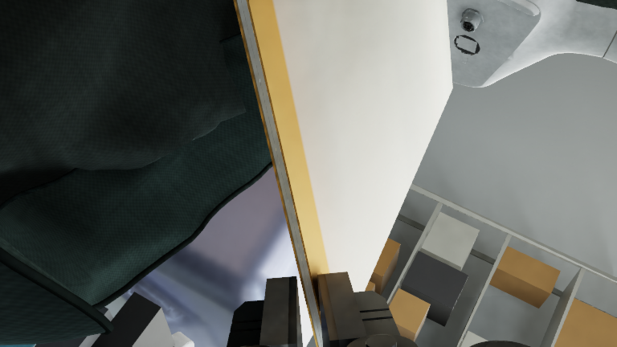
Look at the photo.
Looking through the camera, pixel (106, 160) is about 7.6 inches away.
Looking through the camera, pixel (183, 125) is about 8.3 inches away.
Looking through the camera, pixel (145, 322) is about 12.3 inches away.
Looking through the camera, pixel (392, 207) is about 8.2 inches away.
